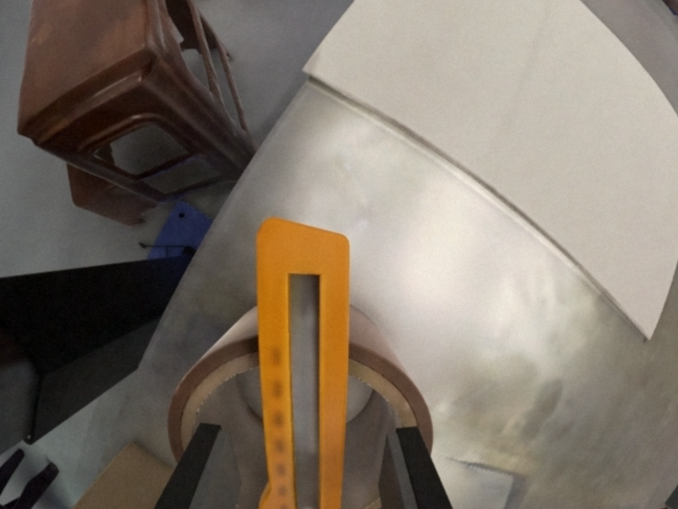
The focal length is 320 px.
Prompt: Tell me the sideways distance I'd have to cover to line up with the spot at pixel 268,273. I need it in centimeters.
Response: Left 1.0 centimeters.

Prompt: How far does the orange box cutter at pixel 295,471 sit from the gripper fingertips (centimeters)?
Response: 1.4 centimeters.

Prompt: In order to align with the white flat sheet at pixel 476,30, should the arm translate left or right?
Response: Right.

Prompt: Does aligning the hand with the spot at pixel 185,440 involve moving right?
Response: No.

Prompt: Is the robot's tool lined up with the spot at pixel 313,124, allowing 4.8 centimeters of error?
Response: No.

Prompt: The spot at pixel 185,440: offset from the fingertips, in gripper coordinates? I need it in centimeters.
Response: Left 4.8 centimeters; down 1.1 centimeters; forward 1.5 centimeters.

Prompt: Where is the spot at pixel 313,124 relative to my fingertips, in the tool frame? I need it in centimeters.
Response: Left 0.1 centimeters; up 11.6 centimeters; forward 11.4 centimeters.

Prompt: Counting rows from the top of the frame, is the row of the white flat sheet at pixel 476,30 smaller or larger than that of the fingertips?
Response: Smaller.

